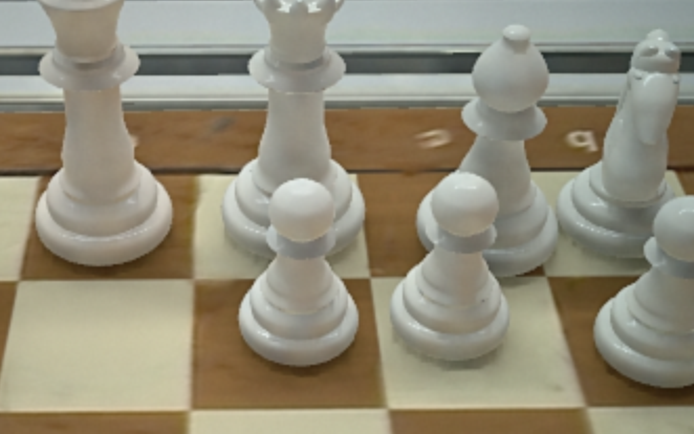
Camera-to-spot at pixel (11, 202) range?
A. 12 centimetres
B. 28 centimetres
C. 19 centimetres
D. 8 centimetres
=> C. 19 centimetres
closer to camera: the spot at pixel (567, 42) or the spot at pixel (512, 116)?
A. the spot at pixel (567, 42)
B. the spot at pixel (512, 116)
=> B. the spot at pixel (512, 116)
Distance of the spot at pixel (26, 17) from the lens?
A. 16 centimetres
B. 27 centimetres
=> B. 27 centimetres
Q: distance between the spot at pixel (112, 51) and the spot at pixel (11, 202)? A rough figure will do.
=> 4 centimetres
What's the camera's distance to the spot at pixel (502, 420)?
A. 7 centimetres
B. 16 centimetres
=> B. 16 centimetres
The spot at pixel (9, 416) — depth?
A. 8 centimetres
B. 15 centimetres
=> B. 15 centimetres
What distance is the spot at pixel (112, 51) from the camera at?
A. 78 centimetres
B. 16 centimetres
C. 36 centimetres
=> B. 16 centimetres
